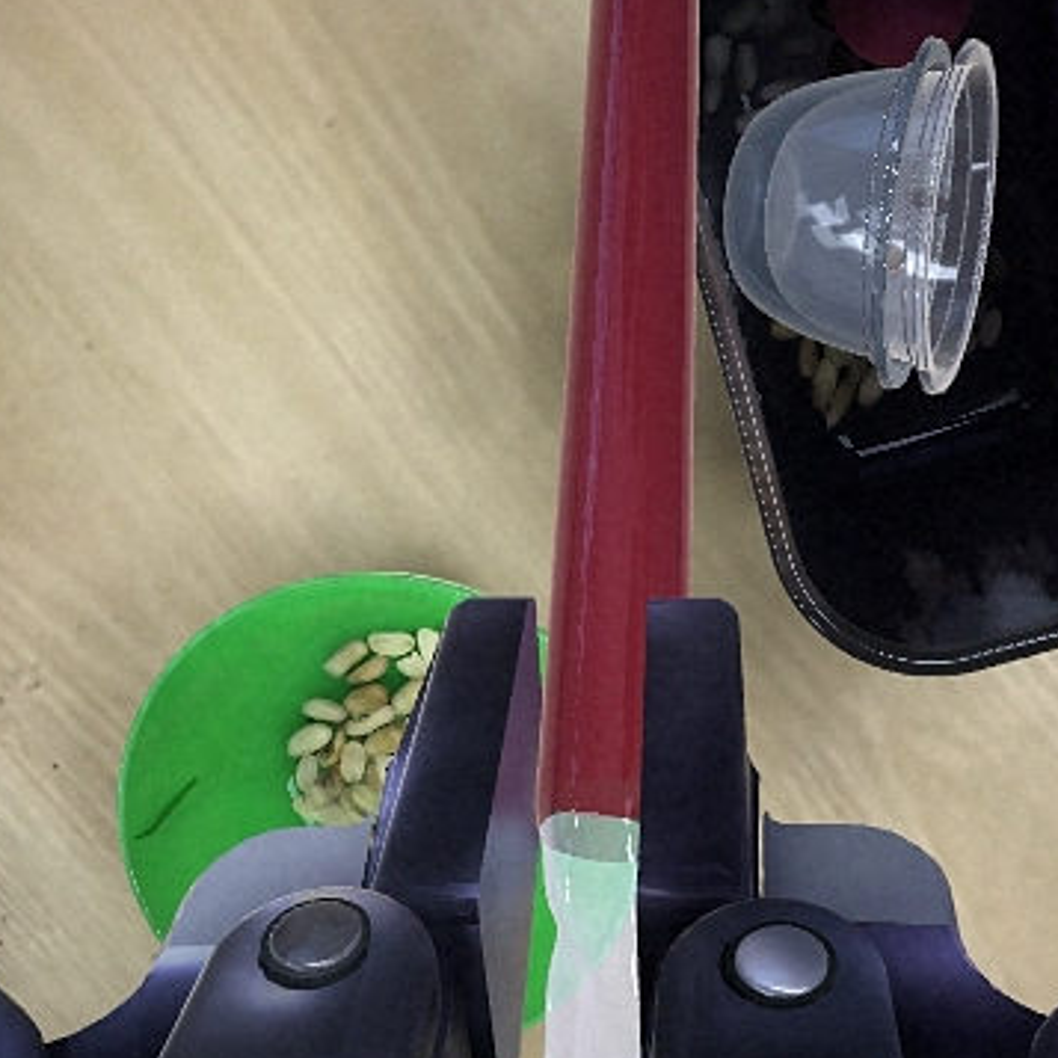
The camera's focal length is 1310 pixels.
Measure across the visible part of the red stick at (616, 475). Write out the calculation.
True size ≈ 1.2 cm
Edge pixels: (557, 472), (692, 481)
Size in pixels = sqrt((692 - 557)^2 + (481 - 472)^2) = 135 px
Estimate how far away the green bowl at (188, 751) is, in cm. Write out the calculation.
True size ≈ 11.9 cm
Edge pixels: (136, 897), (365, 572)
Size in pixels = sqrt((365 - 136)^2 + (897 - 572)^2) = 398 px
Depth = focal length * true size / size in pixels = 1310 * 11.9 / 398 = 39.2 cm
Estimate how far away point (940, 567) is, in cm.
33.4
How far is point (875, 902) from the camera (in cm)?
7.8
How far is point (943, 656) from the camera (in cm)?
27.9
